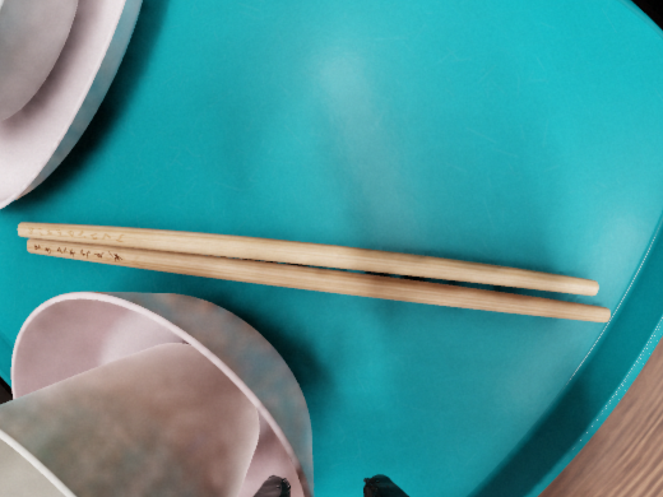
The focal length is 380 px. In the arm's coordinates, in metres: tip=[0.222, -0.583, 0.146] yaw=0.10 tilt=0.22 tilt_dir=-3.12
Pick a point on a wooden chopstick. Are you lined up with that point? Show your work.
Wooden chopstick: pixel (55, 232)
Going straight down, the gripper lands at: (352, 405)
Gap right in the picture ≈ -0.124 m
Gap up in the picture ≈ 0.066 m
Picture right, in the arm's axes = (cos(yaw), sin(yaw)) = (cos(0.10), sin(0.10)) = (0.995, 0.100)
Picture up, in the arm's axes = (-sin(yaw), cos(yaw)) = (-0.100, 0.995)
Move = gap right · picture right + gap up · picture up = -0.124 · (0.995, 0.100) + 0.066 · (-0.100, 0.995) = (-0.130, 0.053) m
Goal = tip + move = (0.222, -0.583) + (-0.130, 0.053) = (0.092, -0.530) m
Distance to move = √((-0.130)² + 0.053²) = 0.140 m
Lined up (within 0.02 m)? 0.140 ≥ 0.02, so no
